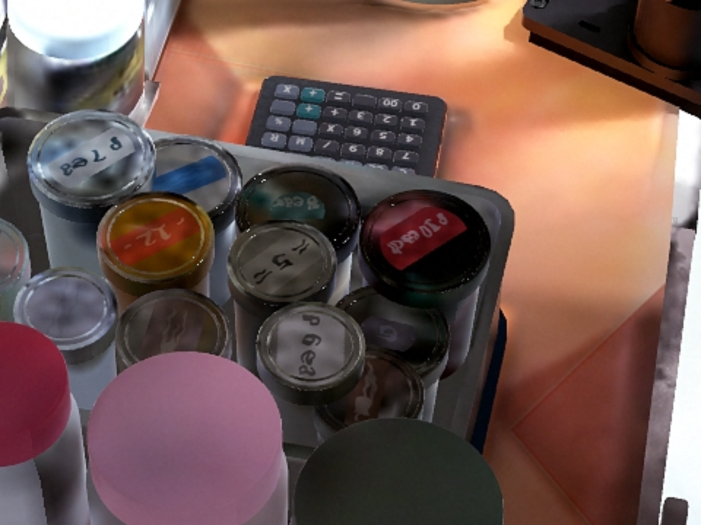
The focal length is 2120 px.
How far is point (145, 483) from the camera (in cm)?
94.7
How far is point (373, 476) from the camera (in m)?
0.972
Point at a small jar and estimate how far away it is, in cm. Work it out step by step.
Location: (438, 242)
Edge pixels: (382, 201), (474, 316)
Apparent size = √((474 − 382)² + (316 − 201)²) = 147 px
True size ≈ 8.2 cm
Distance = focal length × true size ÷ apparent size = 2120 × 8.2 ÷ 147 = 118.3 cm
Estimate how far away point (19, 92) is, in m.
1.245
